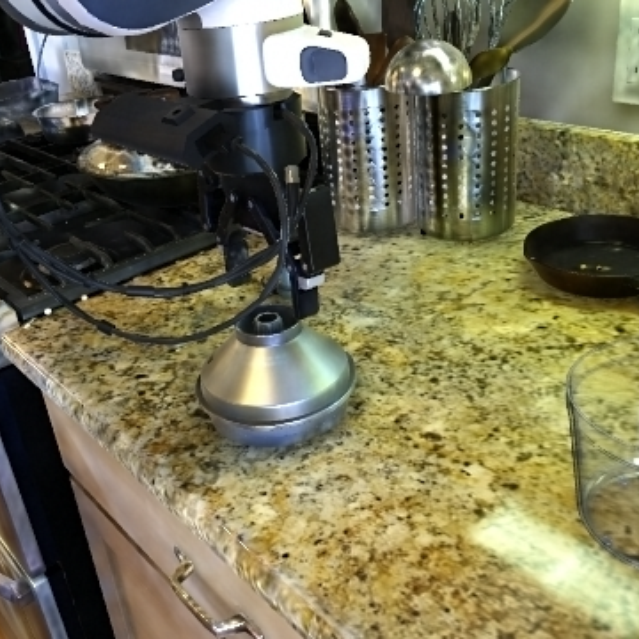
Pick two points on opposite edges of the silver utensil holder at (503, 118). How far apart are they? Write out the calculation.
Actual span ≈ 11.7 cm
Edge pixels: (414, 154), (517, 154)
Span in the image = 517 - 414 = 103 px
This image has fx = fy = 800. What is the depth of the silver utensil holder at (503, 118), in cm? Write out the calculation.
Distance from the camera = focal length * actual span / span in the image = 800 * 11.7 / 103 = 90.9 cm
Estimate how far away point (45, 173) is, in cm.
131.3
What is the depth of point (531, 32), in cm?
80.3
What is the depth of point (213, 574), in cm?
65.5
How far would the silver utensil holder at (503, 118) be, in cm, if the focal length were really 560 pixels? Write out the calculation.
Distance from the camera = focal length * actual span / span in the image = 560 * 11.7 / 103 = 63.6 cm
